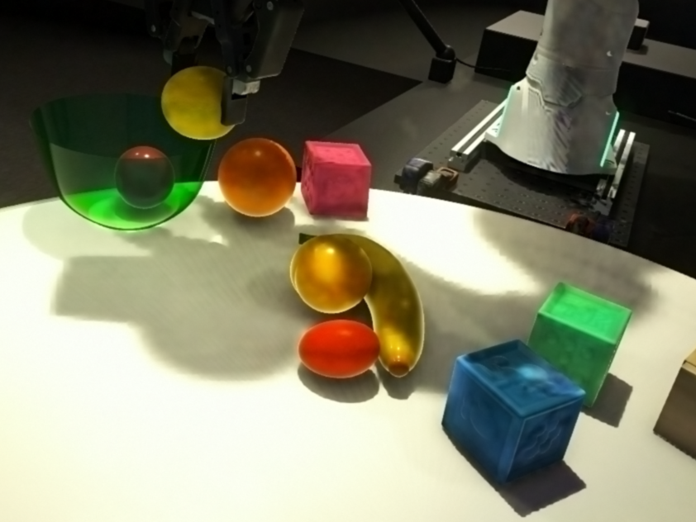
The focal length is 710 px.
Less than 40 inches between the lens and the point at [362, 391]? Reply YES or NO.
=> YES
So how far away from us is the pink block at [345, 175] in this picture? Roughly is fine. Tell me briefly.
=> Roughly 26 inches from the viewpoint.
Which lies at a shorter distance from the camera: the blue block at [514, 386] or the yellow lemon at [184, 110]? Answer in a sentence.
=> That's the blue block.
